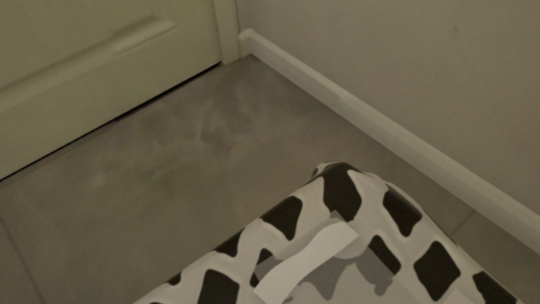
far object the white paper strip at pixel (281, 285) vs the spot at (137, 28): spot at (137, 28)
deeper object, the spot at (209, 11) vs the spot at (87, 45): spot at (209, 11)
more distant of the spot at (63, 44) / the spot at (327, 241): spot at (63, 44)
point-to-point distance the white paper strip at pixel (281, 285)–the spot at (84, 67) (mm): 912
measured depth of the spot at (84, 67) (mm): 1029
